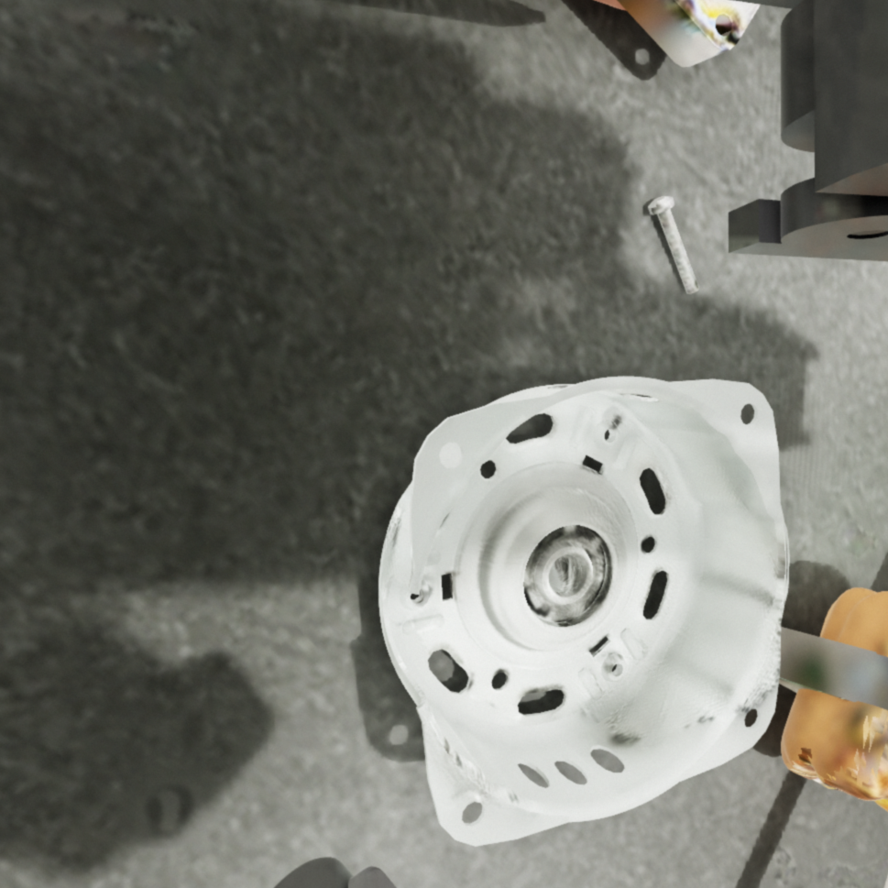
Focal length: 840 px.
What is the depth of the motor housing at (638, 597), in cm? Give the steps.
Actual size ≈ 8.4 cm
Edge pixels: (383, 634), (788, 576)
Apparent size = √((788 - 383)² + (634 - 576)²) = 409 px
Distance from the camera = focal length × actual size / apparent size = 840 × 8.4 / 409 = 17.3 cm
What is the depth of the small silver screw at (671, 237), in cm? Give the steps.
Actual size ≈ 2.3 cm
Edge pixels: (658, 198), (690, 294)
Apparent size = √((690 - 658)² + (294 - 198)²) = 101 px
Distance from the camera = focal length × actual size / apparent size = 840 × 2.3 / 101 = 19.1 cm
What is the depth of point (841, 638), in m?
0.196
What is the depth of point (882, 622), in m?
0.188
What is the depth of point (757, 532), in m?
0.176
